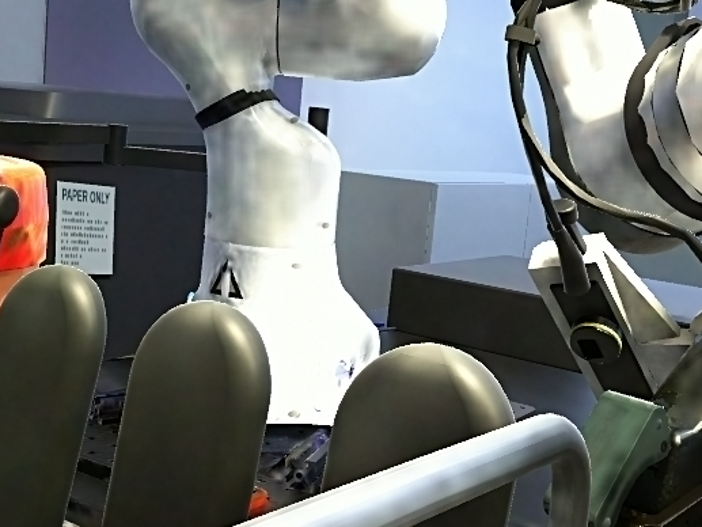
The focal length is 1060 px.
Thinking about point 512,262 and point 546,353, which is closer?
point 546,353

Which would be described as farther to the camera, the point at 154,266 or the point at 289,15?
the point at 154,266

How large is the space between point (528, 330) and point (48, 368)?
47.99 inches

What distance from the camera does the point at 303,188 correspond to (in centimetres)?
84.0

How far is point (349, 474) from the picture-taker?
0.482ft

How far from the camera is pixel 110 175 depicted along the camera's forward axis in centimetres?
199.2

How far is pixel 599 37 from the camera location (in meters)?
0.591

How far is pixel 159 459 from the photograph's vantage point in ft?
0.559

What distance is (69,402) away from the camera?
0.629ft

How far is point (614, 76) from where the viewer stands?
23.03 inches

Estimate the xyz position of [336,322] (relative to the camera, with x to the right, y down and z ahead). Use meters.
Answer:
(-0.012, 0.048, 0.858)

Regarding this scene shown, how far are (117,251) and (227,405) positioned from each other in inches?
75.92

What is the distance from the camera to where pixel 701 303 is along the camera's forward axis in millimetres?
1441

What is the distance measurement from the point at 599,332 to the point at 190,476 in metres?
0.377

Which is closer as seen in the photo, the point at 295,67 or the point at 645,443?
the point at 645,443

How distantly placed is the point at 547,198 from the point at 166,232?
1723 millimetres

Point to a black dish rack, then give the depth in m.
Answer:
(188, 382), 0.169 m

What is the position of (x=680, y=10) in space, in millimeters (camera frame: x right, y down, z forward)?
(167, -128, 540)
